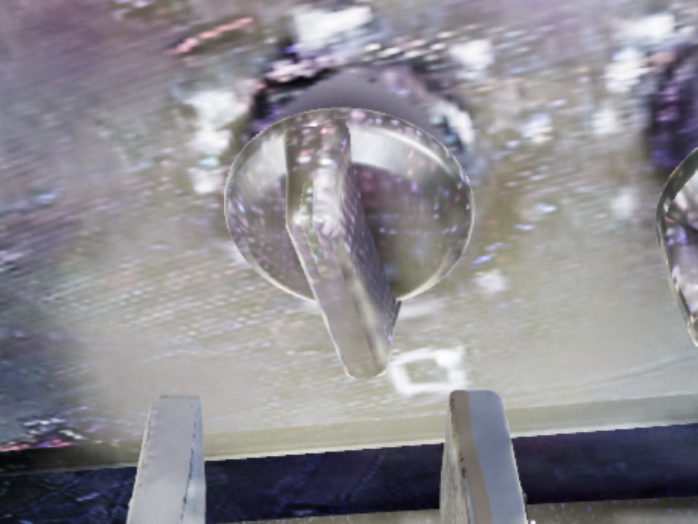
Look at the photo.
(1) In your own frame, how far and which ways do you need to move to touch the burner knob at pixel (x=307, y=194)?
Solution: Left 0.003 m, up 0.031 m, forward 0.021 m
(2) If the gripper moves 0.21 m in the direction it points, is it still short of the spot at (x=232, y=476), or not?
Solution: Nope
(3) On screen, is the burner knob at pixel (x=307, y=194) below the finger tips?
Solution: Nope
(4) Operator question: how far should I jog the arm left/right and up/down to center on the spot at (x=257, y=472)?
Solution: Left 0.023 m, down 0.128 m
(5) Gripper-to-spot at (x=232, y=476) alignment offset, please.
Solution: Left 0.032 m, down 0.132 m
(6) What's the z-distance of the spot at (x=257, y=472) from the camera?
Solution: 0.342 m
